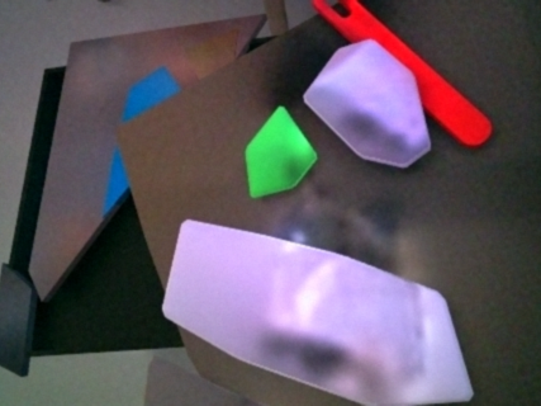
From where this photo was taken, how far away is the white faceted chunk at x=371, y=102? Measure in cm. Tell me briefly.
Roughly 42.0 centimetres from the viewpoint.
Compute the norm of the vector from the white faceted chunk at x=371, y=102 to the spot at x=390, y=71. Measure in cm. Answer in a sentence.
I get 2.5 centimetres.
How far off is the spot at x=409, y=124 from the spot at x=319, y=8? Measure in cm. Answer in a sentence.
My estimate is 12.0 centimetres.
What's the camera depth reading for the spot at x=446, y=97? Measure in cm. Answer in a sentence.
The spot at x=446, y=97 sits about 43.5 centimetres away.
